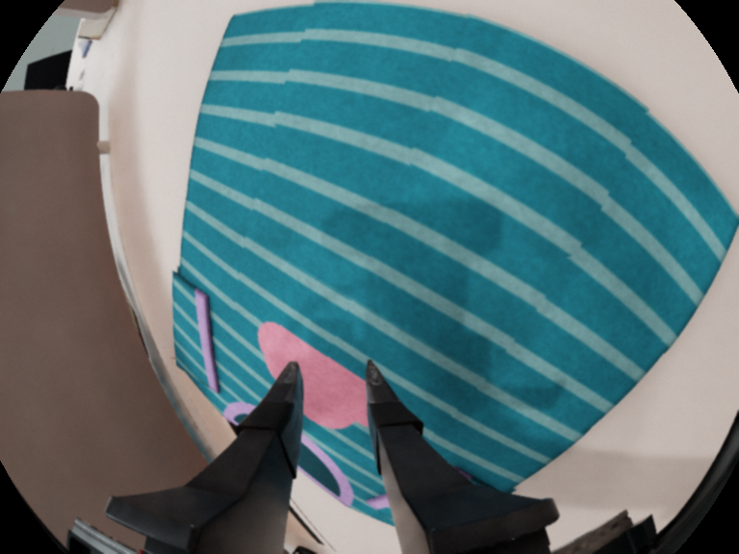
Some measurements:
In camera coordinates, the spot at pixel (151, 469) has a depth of 23.6 centimetres.
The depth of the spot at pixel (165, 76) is 17.6 centimetres.
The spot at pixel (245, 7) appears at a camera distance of 12.7 centimetres.
